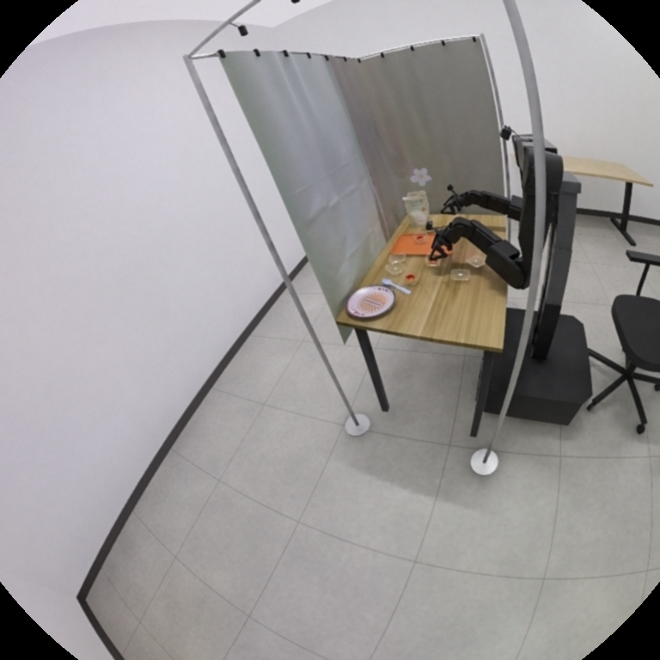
Depth estimate for the white sugar pouch at 418,207, please. Give it in cm. Answer in JSON.
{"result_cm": 138.5}
Let me know the depth of the white printed plate at 368,298. Give it in cm. Answer in JSON.
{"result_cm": 109.9}
Which of the spot at 519,592 and the spot at 591,467 is the camera farther from? Answer in JSON.
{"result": "spot at 591,467"}
